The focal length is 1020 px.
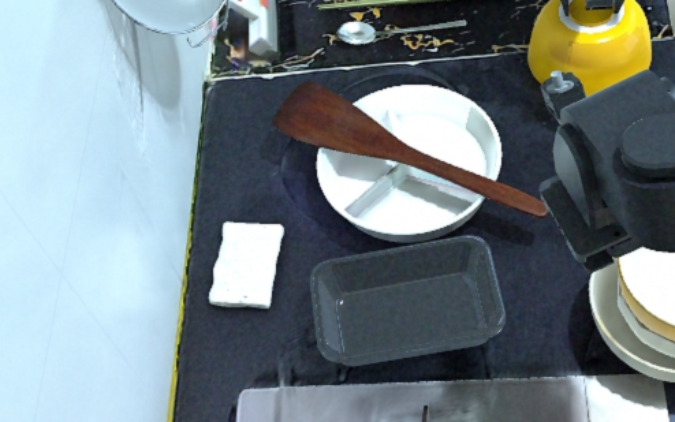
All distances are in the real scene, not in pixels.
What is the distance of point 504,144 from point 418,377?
0.955 ft

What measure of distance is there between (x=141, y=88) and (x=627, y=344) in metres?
0.524

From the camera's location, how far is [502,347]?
995 millimetres

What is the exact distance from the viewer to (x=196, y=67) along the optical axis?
3.933ft

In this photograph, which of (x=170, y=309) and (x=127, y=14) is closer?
(x=127, y=14)

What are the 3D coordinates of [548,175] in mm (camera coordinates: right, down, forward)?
(224, -38, 1096)

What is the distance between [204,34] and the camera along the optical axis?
124.8 centimetres

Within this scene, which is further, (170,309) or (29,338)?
(170,309)

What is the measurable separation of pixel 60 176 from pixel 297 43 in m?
0.536

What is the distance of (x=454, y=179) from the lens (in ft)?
3.447

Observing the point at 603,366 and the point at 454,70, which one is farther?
the point at 454,70

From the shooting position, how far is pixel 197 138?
3.880ft

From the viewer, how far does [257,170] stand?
3.800ft

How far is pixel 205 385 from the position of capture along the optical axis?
1.018m

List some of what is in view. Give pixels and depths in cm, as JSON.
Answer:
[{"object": "white sponge", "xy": [238, 265], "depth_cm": 107.1}, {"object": "metal spoon", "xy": [355, 30], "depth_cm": 124.8}, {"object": "dark grey rectangular dish", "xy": [346, 290], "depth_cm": 104.2}, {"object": "brown wooden spatula", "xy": [346, 129], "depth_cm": 111.1}]

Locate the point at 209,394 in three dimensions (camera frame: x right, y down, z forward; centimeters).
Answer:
(-12.7, 18.2, 101.3)

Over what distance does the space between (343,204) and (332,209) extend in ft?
0.053

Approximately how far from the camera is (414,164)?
106.9 cm
